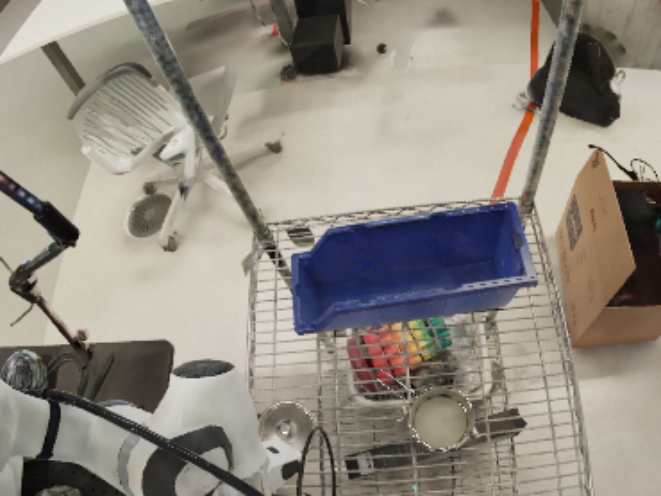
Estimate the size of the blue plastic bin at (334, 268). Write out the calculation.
Physical size ≈ 37.1 cm
Edge pixels: (291, 285), (530, 251)
Size in the image = √((530 - 291)² + (285 - 251)²) = 241 px
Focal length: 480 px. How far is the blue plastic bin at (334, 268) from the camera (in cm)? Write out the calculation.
Distance from the camera = focal length × physical size / size in the image = 480 × 37.1 / 241 = 73.9 cm
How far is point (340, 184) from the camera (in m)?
1.801
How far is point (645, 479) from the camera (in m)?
1.243
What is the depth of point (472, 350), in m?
1.226
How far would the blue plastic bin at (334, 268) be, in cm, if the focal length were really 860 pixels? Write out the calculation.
Distance from the camera = focal length × physical size / size in the image = 860 × 37.1 / 241 = 132.4 cm
